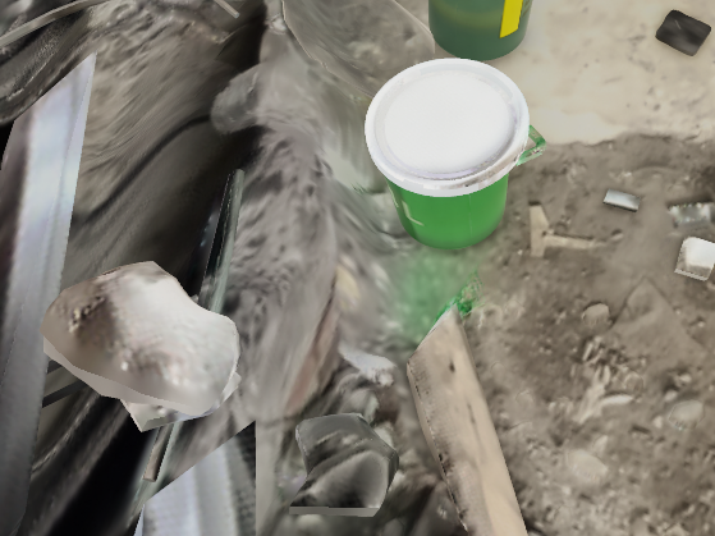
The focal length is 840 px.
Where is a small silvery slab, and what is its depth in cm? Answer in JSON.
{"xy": [612, 200], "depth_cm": 126.1}
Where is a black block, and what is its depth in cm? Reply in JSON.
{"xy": [688, 30], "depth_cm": 135.0}
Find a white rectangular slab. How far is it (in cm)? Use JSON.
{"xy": [701, 260], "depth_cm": 119.9}
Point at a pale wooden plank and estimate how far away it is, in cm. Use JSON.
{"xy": [477, 481], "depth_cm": 101.9}
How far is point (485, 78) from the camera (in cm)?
114.6
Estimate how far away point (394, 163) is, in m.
1.095
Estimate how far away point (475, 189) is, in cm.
106.9
